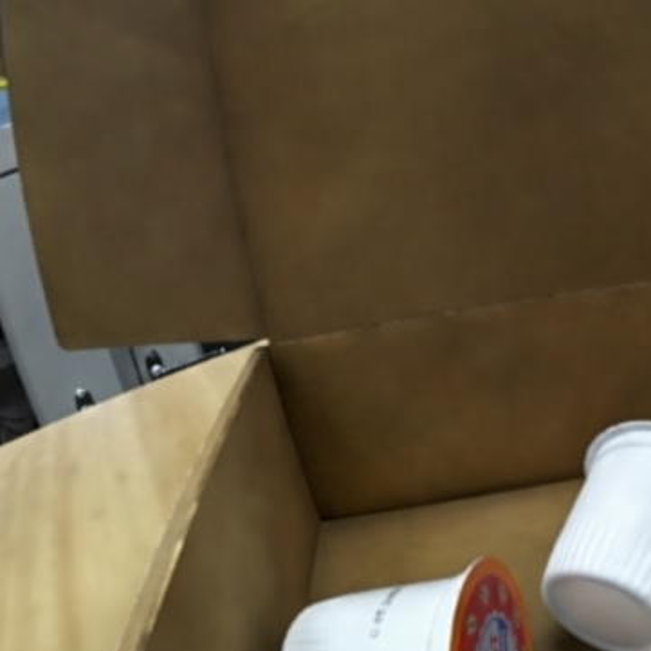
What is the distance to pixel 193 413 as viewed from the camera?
0.36 meters

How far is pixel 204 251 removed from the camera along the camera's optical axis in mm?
192

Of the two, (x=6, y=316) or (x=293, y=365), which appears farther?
(x=6, y=316)

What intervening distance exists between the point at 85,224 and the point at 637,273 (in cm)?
16.4

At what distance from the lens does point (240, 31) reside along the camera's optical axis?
18.7 cm

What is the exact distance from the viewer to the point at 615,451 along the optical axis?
0.15m

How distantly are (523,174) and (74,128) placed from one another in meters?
0.13

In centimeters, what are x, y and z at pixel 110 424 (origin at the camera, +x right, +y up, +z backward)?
(-13.1, -5.5, -37.5)

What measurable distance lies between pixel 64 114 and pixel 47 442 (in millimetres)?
264

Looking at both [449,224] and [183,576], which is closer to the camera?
[183,576]

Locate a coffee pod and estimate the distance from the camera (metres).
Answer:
[623, 547], 0.122 metres

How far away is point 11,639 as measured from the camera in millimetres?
205

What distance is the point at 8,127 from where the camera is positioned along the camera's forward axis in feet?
2.42

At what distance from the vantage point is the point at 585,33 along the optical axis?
0.17 m

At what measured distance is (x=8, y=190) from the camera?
74.4 cm

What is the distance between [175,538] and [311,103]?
0.13m

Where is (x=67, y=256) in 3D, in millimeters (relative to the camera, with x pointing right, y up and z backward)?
(-72, 21, -171)
